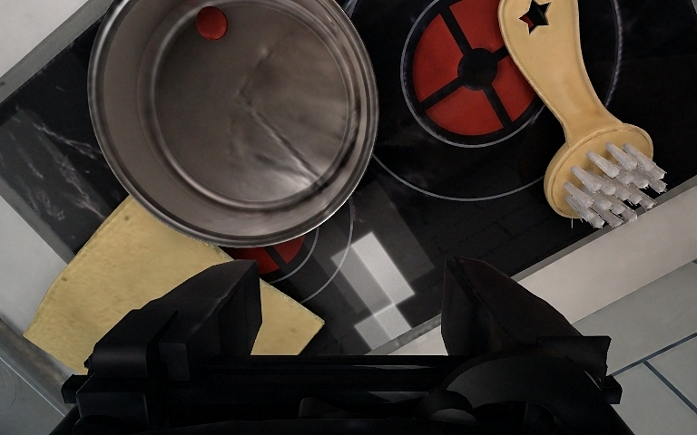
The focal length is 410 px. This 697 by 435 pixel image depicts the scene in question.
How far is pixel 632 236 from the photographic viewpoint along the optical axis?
187 mm

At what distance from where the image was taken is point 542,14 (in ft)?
0.511

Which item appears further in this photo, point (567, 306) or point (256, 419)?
point (567, 306)

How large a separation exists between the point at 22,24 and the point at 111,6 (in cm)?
6.4

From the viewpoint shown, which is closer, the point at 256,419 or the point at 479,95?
the point at 256,419

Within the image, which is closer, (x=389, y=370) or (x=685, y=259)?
(x=389, y=370)

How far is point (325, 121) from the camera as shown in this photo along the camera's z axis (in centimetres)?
16.7

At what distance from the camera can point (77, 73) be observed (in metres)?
0.164

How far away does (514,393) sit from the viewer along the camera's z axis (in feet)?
0.208

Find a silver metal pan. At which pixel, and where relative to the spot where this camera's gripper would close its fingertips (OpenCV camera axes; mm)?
(230,124), offset (-47, -59, 48)

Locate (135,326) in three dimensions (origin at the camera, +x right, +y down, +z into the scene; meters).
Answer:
(-0.039, 0.020, 0.075)

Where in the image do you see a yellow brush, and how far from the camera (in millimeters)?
(602,164), 145 millimeters

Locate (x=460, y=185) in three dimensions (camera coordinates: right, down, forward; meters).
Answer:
(0.048, -0.014, 0.176)

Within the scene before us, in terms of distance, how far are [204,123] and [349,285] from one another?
9.4 cm

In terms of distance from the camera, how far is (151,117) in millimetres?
166

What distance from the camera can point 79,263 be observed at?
0.586 feet

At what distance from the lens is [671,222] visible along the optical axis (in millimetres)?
185

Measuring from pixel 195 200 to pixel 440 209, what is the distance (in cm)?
10.3

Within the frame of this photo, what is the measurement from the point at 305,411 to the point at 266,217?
12.0 centimetres
